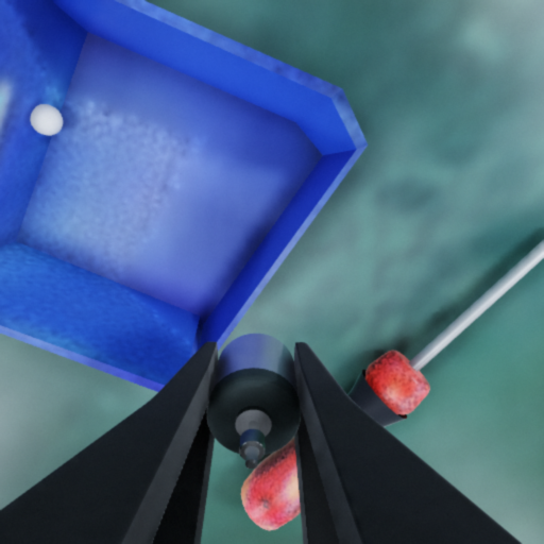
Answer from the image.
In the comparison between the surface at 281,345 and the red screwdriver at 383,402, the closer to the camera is the surface at 281,345.
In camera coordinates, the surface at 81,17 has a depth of one hundred forty-one millimetres.
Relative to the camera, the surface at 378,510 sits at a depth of fifty-one millimetres.
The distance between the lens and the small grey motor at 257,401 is ninety-three millimetres.
